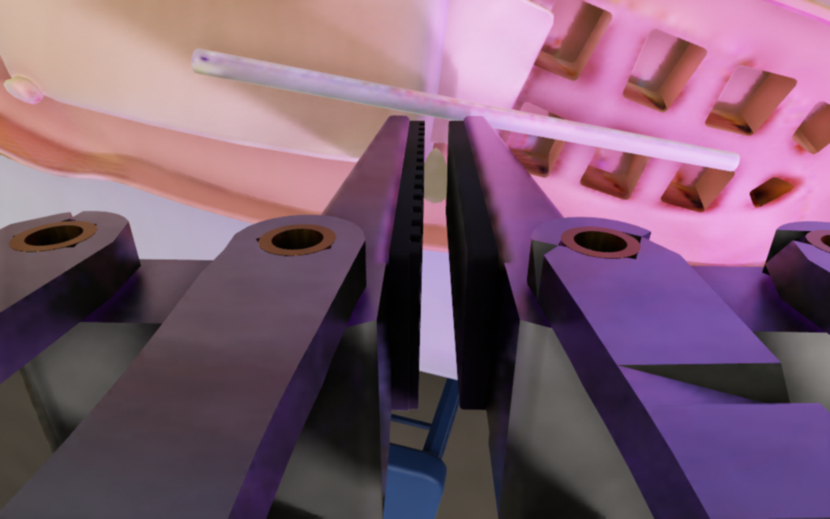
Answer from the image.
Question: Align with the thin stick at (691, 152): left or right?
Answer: Right.

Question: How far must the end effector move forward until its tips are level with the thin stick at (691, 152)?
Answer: 0.007 meters.

